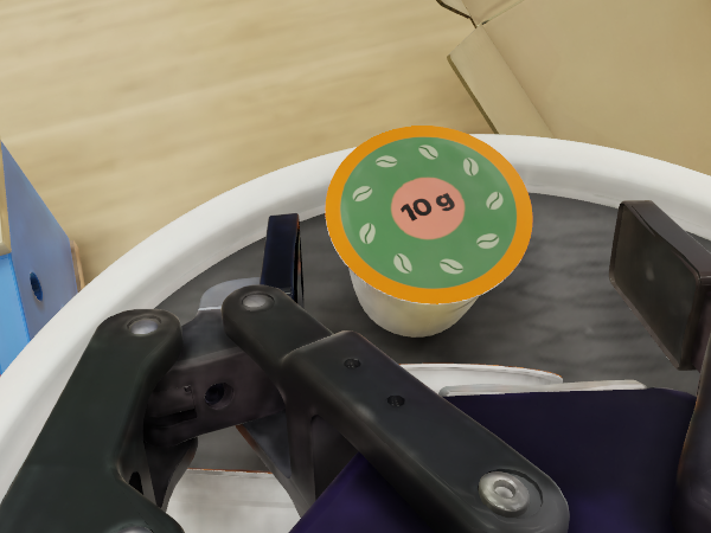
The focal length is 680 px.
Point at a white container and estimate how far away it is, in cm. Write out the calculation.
Position in the image: (447, 236)
Opposite edges: (352, 282), (499, 152)
Size in the image = √((499 − 352)² + (282 − 152)²) = 196 px
Physical size ≈ 5.0 cm
Distance = focal length × physical size ÷ size in the image = 680 × 5.0 ÷ 196 = 17.3 cm
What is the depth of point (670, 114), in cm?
34.7
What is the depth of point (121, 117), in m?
0.480
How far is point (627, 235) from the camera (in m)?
0.156
